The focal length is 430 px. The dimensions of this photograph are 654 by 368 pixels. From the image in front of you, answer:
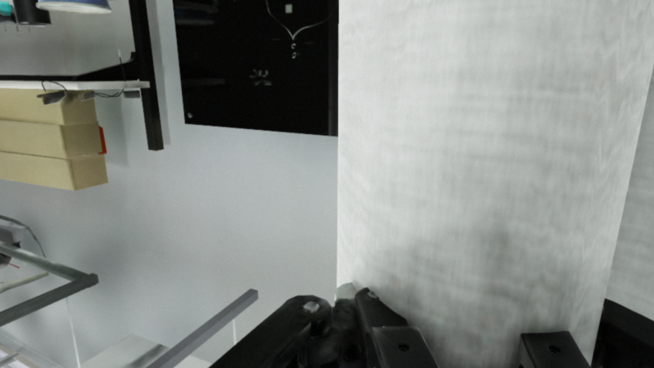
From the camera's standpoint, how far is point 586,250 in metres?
0.09

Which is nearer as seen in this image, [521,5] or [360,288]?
[521,5]

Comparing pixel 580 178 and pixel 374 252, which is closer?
pixel 580 178

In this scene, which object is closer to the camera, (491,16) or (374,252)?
(491,16)

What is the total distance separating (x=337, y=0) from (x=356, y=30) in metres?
1.31

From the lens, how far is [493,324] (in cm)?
9.6

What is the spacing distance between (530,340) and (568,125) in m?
0.05

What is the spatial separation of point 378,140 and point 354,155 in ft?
0.06

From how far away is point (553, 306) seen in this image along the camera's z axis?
3.70 inches

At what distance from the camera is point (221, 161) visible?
175.0cm

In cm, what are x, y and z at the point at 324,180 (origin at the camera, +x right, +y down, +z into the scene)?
(-0.8, -1.3, 152.9)

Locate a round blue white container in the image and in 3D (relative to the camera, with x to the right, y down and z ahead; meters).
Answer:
(47, 1), at (-0.929, -0.605, 1.439)

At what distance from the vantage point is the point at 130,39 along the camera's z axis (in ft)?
5.98

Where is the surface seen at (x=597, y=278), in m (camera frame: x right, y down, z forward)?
(0.062, 0.022, 0.097)

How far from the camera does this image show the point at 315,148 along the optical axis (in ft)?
4.98

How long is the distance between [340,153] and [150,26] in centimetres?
186.6

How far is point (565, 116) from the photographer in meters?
0.08

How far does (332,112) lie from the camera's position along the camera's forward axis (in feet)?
4.68
